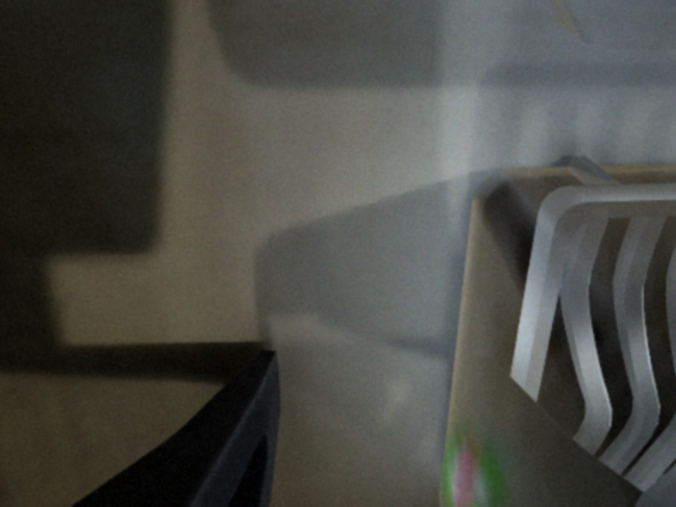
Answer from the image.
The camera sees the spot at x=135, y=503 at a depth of 2.6 inches.
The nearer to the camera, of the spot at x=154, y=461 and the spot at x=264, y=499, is the spot at x=154, y=461.
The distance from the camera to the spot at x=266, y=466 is 4.1 inches.
